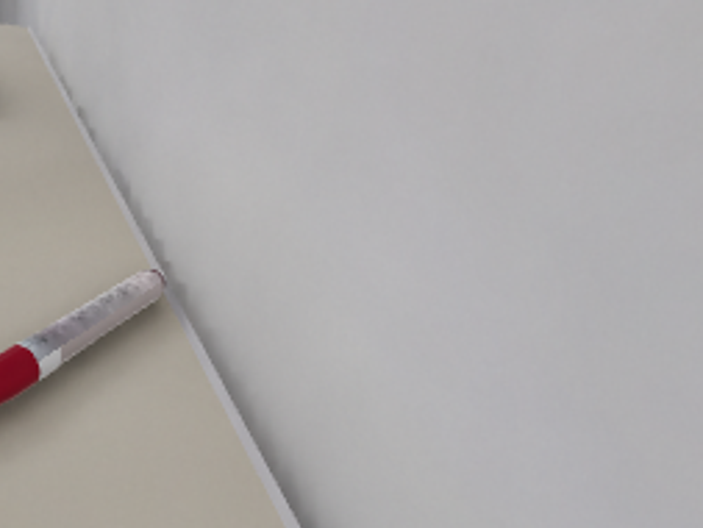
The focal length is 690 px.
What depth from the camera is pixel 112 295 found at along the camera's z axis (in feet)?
0.927

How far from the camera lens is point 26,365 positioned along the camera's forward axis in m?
0.227

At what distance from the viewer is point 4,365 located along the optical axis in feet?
0.721

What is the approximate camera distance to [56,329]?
0.816ft
